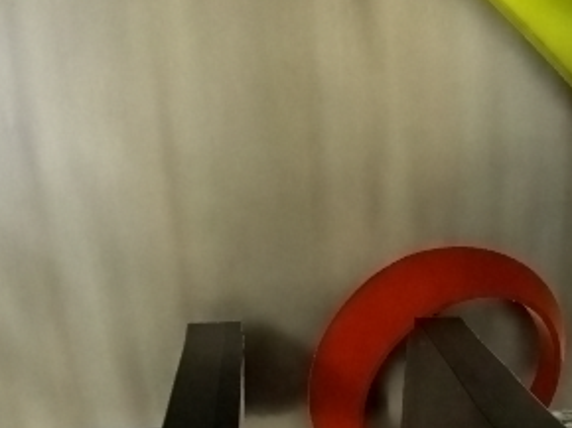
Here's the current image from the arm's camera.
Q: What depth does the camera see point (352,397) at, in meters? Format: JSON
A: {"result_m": 0.082}
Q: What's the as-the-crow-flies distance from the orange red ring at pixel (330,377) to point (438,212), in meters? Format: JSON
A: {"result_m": 0.028}
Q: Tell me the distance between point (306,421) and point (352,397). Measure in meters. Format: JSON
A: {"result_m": 0.013}
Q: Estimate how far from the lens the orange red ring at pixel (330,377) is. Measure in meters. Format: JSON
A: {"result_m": 0.084}
